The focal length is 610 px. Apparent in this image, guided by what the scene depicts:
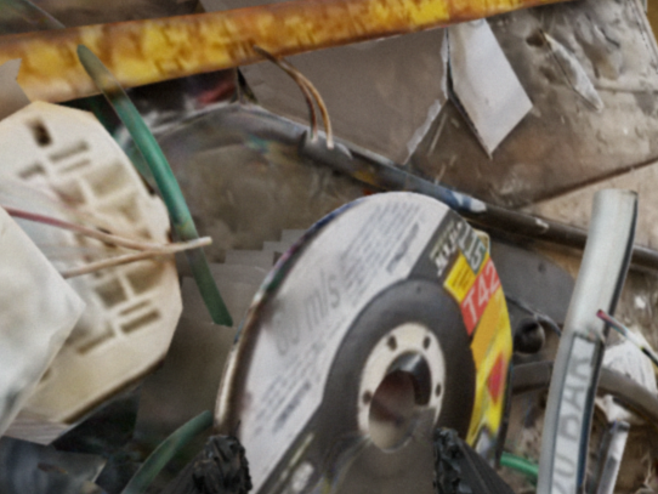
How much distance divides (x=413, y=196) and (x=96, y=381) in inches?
3.42

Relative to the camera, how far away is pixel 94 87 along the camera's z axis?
0.161 metres

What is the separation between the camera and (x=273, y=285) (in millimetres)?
125

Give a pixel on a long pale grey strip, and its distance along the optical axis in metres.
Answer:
(552, 481), 0.170 metres

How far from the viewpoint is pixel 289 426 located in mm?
129

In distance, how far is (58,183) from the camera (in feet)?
0.443

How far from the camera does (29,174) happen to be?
0.435 ft

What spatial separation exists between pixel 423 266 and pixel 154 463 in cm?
8.0

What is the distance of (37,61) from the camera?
15.4 cm

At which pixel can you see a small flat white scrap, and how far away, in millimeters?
(493, 83), 273 millimeters

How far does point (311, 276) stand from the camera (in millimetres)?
132

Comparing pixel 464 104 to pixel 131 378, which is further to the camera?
pixel 464 104

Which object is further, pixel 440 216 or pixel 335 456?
pixel 440 216

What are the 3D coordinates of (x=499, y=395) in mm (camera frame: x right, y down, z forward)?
(53, 46, 188)

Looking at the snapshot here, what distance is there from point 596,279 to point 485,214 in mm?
76

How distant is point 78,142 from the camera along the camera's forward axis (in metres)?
0.138

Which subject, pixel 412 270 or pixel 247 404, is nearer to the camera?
pixel 247 404

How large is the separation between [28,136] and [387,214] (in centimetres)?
8.2

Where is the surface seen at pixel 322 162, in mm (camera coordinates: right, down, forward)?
(-2, -29, 215)
